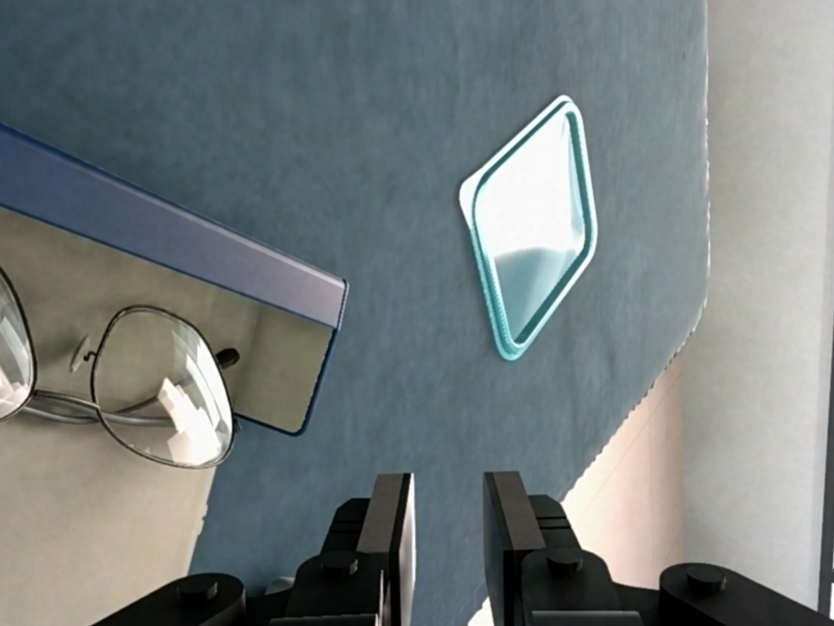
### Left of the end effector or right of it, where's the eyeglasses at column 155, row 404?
left

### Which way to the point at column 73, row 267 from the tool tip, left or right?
left

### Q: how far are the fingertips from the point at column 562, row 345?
approximately 14.5 inches

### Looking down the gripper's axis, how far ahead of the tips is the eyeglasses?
approximately 2.8 inches

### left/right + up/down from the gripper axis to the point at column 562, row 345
right 3.1 inches and down 1.4 inches

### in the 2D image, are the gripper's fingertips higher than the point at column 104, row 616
yes

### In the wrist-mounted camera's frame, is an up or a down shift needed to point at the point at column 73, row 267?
up

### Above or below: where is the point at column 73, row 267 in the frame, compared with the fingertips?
above

